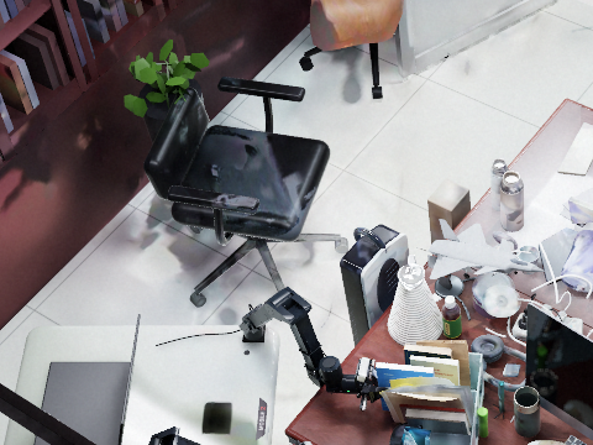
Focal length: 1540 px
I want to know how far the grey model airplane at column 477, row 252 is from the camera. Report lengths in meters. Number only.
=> 4.56
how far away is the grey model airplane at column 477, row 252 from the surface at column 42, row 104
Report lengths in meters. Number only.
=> 1.91
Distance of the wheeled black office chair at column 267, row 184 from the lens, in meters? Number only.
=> 5.49
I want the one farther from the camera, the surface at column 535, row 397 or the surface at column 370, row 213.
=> surface at column 370, row 213
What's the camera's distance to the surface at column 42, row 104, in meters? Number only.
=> 5.66
